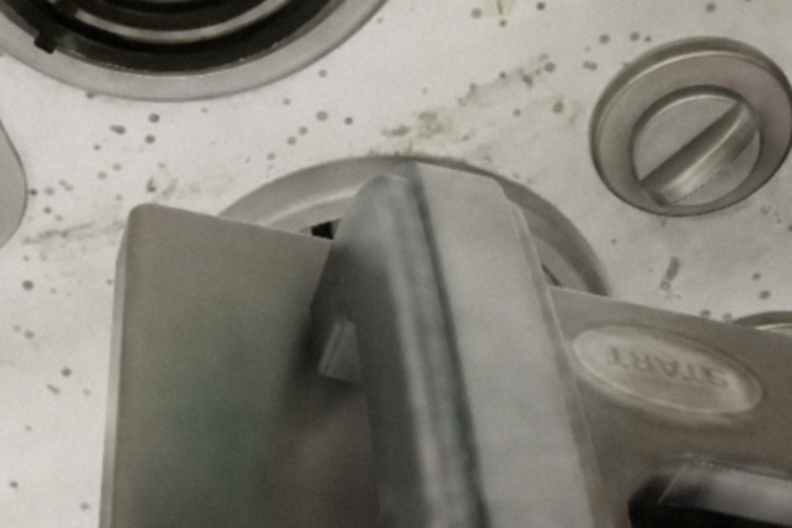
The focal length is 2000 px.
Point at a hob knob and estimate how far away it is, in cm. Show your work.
Location: (682, 140)
Edges: (627, 145), (762, 145)
Apparent span = 762 − 627 = 135 px
True span ≈ 3.5 cm
Distance from the camera = focal length × true span ÷ apparent span = 2000 × 3.5 ÷ 135 = 51.9 cm
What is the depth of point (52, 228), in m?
0.56
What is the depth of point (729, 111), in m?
0.52
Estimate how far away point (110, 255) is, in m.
0.56
